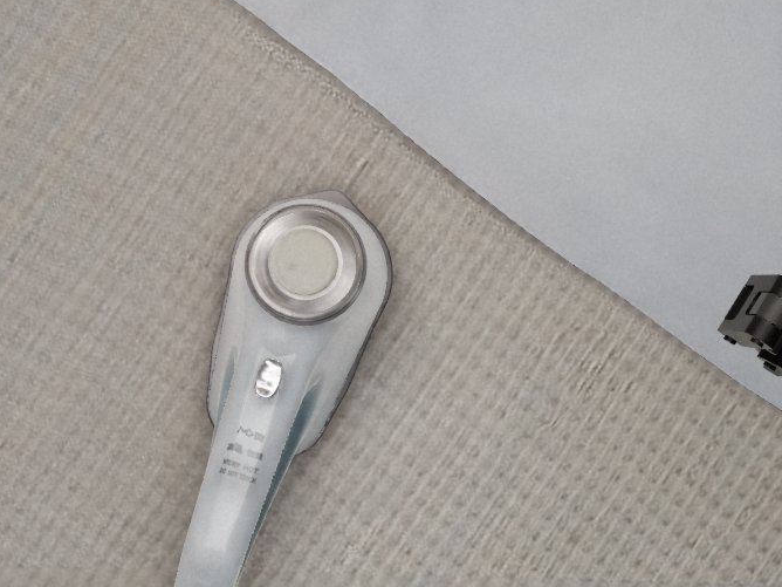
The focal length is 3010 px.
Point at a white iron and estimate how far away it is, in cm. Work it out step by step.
Location: (300, 340)
Edge pixels: (253, 544), (328, 189)
Apparent size = sqrt((328 - 253)**2 + (544 - 189)**2) = 363 px
Physical size ~ 17.6 cm
Depth = focal length * physical size / apparent size = 3010 * 17.6 / 363 = 145.9 cm
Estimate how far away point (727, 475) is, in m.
1.462
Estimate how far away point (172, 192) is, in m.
1.478
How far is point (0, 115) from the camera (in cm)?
148.1
